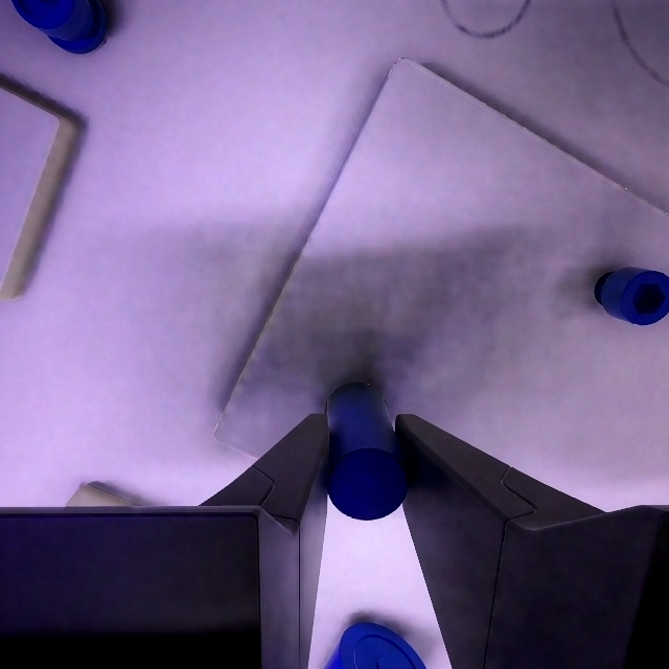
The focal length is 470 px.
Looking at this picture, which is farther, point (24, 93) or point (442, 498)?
point (24, 93)

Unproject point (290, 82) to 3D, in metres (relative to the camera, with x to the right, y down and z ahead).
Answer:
(-0.011, -0.064, 0.119)

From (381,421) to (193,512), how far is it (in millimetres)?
73

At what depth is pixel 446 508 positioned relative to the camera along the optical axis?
76 mm

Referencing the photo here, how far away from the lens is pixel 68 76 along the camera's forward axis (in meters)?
0.12

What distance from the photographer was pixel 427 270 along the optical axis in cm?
11.8

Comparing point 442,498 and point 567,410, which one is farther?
point 567,410

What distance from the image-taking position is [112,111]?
0.12 m

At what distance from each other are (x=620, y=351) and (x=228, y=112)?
4.73 inches

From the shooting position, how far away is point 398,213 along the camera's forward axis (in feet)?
0.38

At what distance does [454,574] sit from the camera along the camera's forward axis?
74 mm

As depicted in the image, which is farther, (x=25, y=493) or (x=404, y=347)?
(x=25, y=493)

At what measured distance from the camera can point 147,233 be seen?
127 mm

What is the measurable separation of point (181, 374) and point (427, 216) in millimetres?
81

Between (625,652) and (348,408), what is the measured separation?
7.4cm

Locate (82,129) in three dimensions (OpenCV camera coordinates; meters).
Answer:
(-0.064, -0.052, 0.120)

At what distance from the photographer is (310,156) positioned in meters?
0.12
